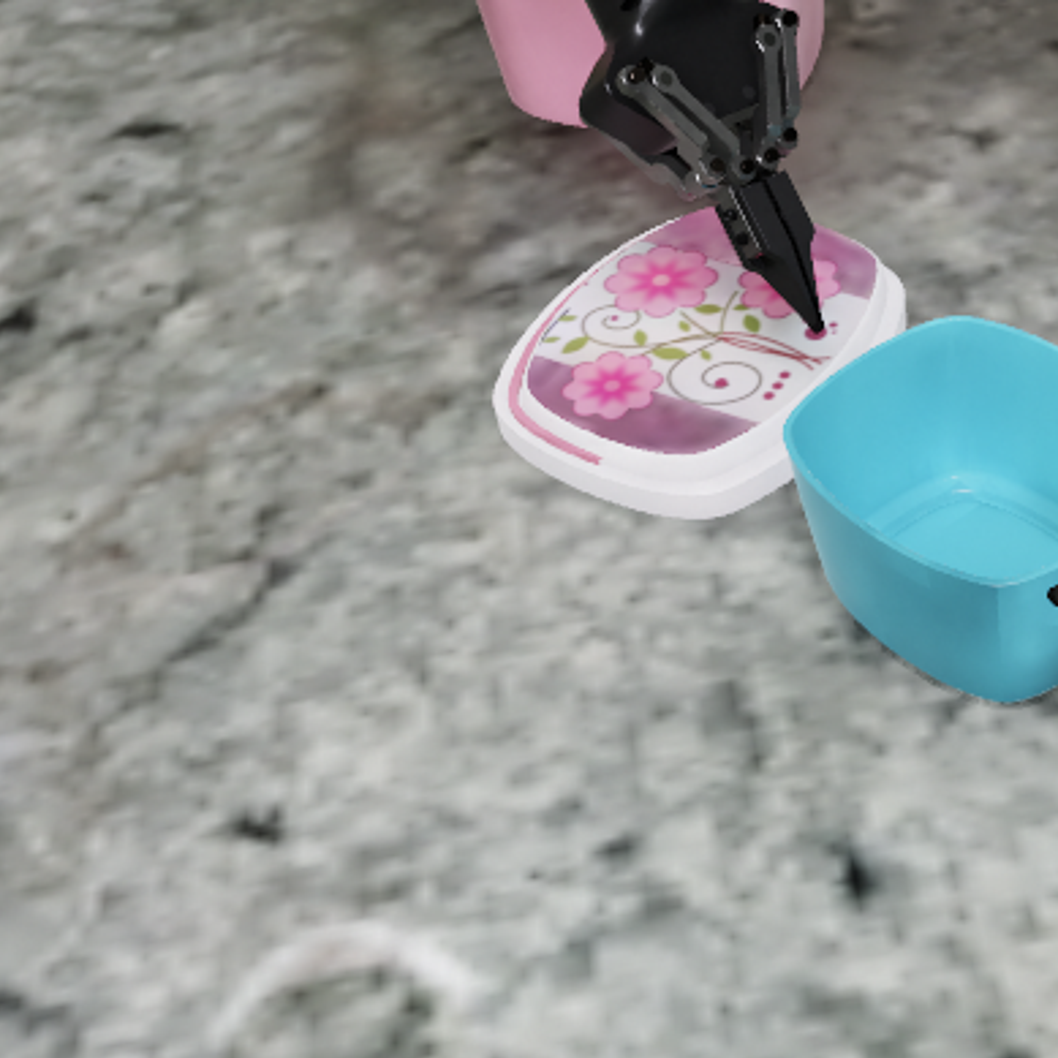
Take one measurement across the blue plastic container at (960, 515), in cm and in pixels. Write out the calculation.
Physical span ≈ 13.0 cm
Opposite edges: (894, 649), (1048, 342)
Span in pixels = √((1048 − 894)² + (649 − 342)²) = 343 px
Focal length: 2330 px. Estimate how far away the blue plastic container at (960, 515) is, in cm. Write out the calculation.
Depth = focal length × physical span / span in pixels = 2330 × 13.0 / 343 = 88.3 cm
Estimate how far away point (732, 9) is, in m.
0.889
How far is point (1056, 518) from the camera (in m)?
0.908
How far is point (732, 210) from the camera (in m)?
0.882
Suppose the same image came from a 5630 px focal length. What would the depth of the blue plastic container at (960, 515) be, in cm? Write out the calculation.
Depth = focal length × physical span / span in pixels = 5630 × 13.0 / 343 = 213.4 cm
